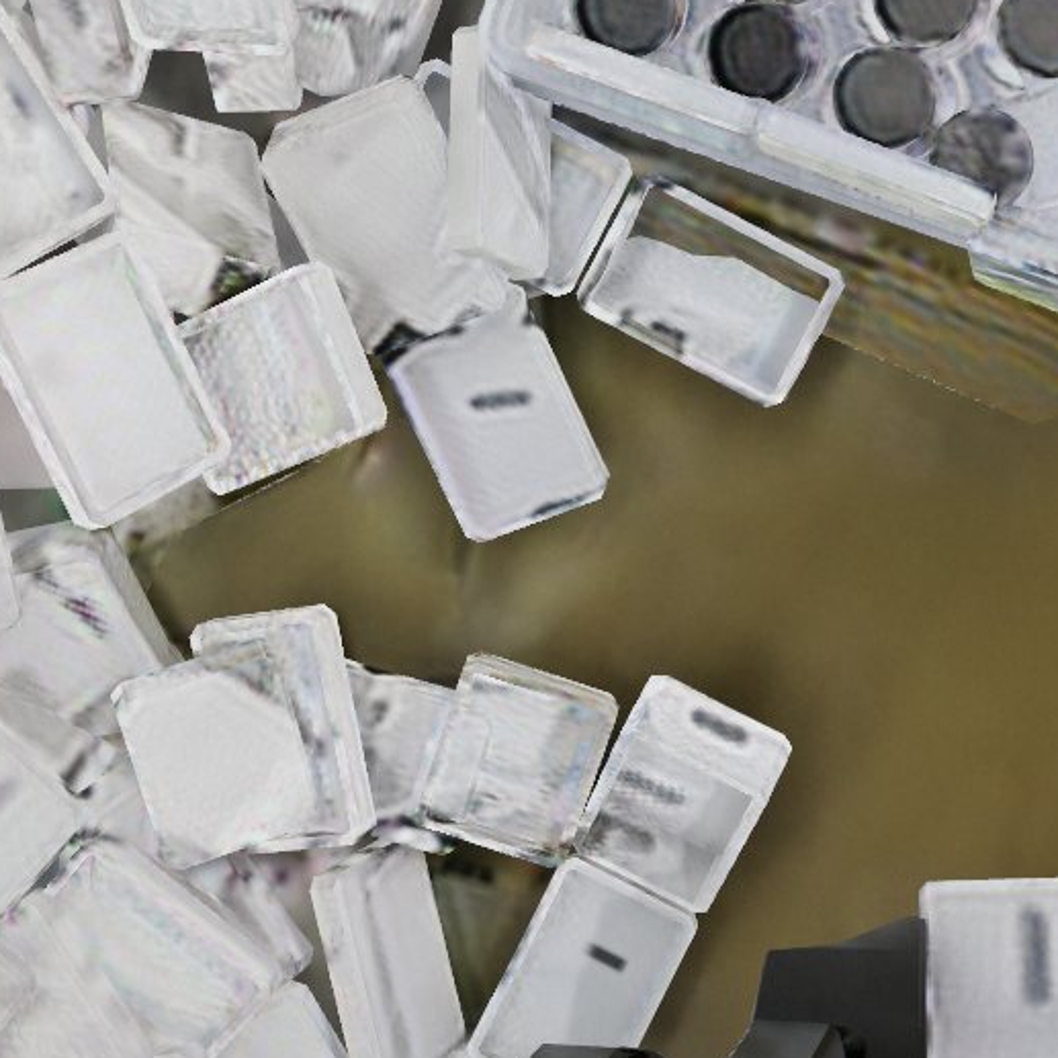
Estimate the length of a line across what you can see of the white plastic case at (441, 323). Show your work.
Real size ≈ 5.5 cm
Edge pixels: (328, 104), (543, 519)
Apparent size = √((543 − 328)² + (519 − 104)²) = 467 px
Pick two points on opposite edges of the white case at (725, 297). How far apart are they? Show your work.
Real size ≈ 2.7 cm
Edge pixels: (607, 235), (814, 345)
Apparent size = √((814 − 607)² + (345 − 235)²) = 234 px
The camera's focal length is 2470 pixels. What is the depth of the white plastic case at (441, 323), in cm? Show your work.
Depth = focal length × real size ÷ apparent size = 2470 × 5.5 ÷ 467 = 29.1 cm
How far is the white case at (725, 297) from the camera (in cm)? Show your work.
Depth = focal length × real size ÷ apparent size = 2470 × 2.7 ÷ 234 = 28.5 cm
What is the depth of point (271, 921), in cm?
29.2
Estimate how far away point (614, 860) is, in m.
0.292
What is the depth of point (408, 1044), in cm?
28.9
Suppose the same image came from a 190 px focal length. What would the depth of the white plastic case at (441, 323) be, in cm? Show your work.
Depth = focal length × real size ÷ apparent size = 190 × 5.5 ÷ 467 = 2.2 cm
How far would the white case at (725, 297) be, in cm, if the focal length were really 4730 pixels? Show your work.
Depth = focal length × real size ÷ apparent size = 4730 × 2.7 ÷ 234 = 54.6 cm
